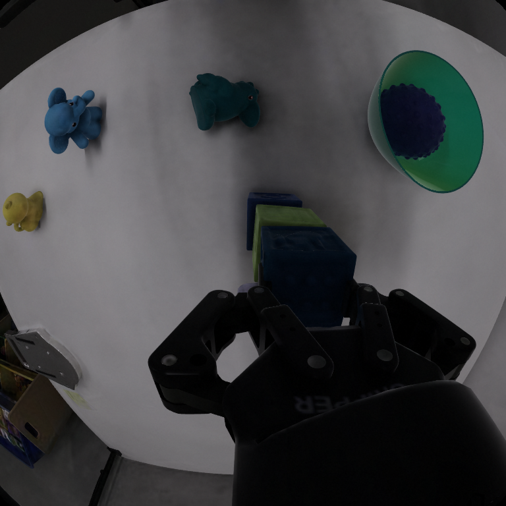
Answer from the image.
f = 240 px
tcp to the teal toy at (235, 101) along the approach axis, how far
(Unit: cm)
9.3 centimeters
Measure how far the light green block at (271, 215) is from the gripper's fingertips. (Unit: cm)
5.6 centimeters
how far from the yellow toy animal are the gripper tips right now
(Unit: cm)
37.2 centimeters
